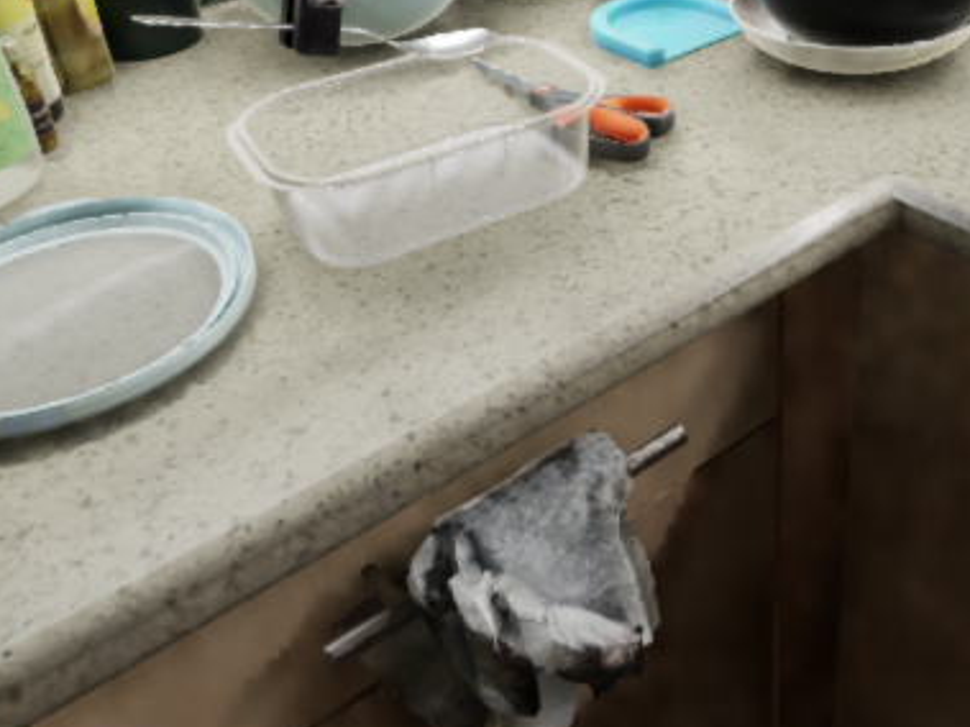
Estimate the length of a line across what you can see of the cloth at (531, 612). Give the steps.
True size: about 14.3 cm
Opposite edges: (427, 720), (626, 514)
Size in the image = sqrt((626 - 427)^2 + (720 - 514)^2) = 286 px
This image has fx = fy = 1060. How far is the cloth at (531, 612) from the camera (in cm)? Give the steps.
Distance from the camera = focal length * true size / size in the image = 1060 * 14.3 / 286 = 53.0 cm
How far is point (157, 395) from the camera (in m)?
0.474
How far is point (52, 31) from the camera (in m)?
0.736
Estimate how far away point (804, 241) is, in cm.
55.8
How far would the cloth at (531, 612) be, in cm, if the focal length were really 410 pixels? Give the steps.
Distance from the camera = focal length * true size / size in the image = 410 * 14.3 / 286 = 20.5 cm
